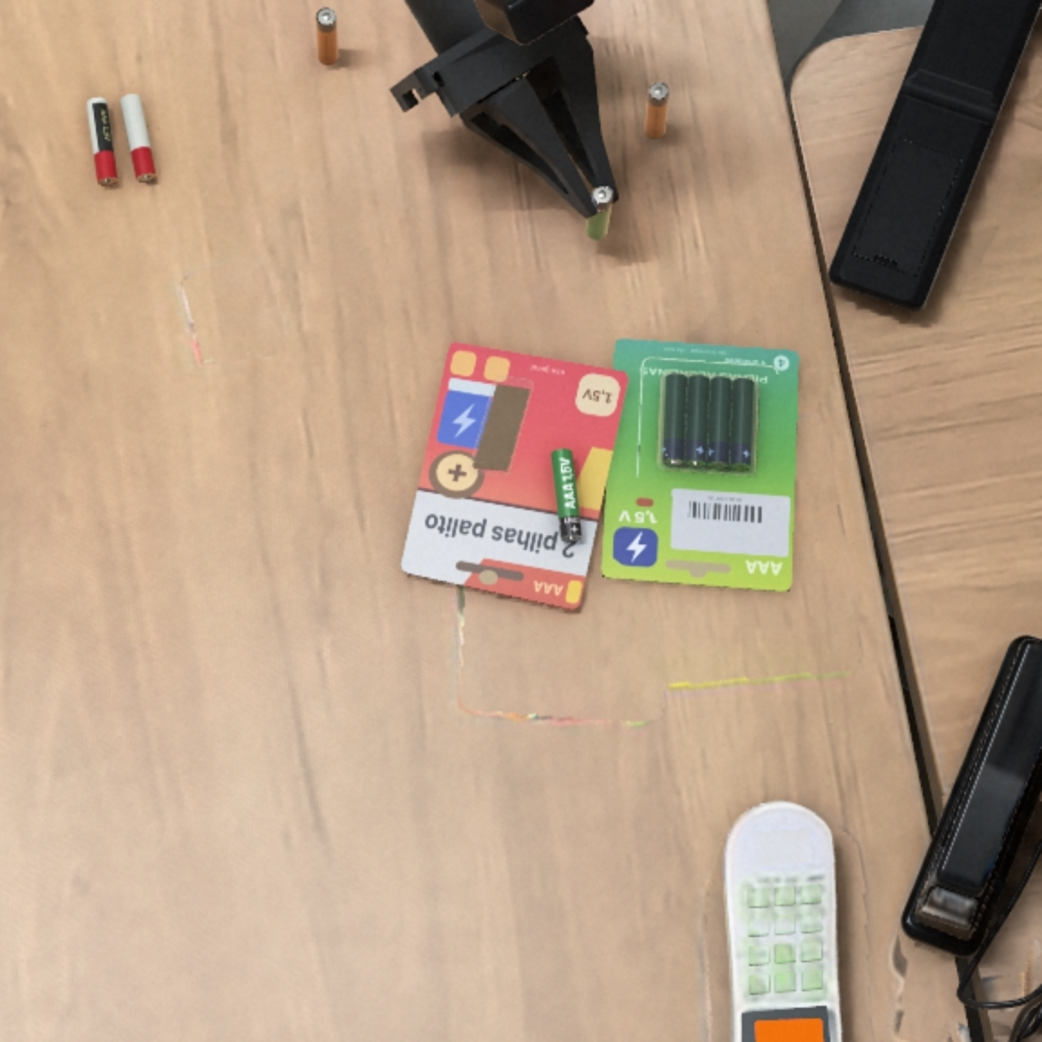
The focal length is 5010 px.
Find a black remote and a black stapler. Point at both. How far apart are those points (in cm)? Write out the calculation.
Black remote: at (948, 73), depth ~ 240.8 cm
Black stapler: at (975, 872), depth ~ 224.1 cm
Gap in the image plane ~ 37.3 cm
Depth gap = 240.8 - 224.1 = 16.7 cm
Straight-line distance = sqrt(gap in the image plane**2 + depth gap**2) = sqrt(37.3**2 + 16.7**2) = 40.9 cm
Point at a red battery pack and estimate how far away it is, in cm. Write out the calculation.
Pixel: (462, 530)
Edge pixels: (425, 453), (603, 492)
Size in pixels = sqrt((603 - 425)**2 + (492 - 453)**2) = 182 px
Actual size ~ 8.6 cm
Distance = focal length * actual size / size in pixels = 5010 * 8.6 / 182 = 236.7 cm
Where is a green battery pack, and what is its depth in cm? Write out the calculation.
Pixel: (726, 476)
Edge pixels: (611, 459), (795, 470)
Size in pixels = sqrt((795 - 611)**2 + (470 - 459)**2) = 184 px
Actual size ~ 8.6 cm
Distance = focal length * actual size / size in pixels = 5010 * 8.6 / 184 = 234.2 cm
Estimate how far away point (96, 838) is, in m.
2.32
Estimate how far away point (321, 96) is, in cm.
244.5
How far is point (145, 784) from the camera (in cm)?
232.6
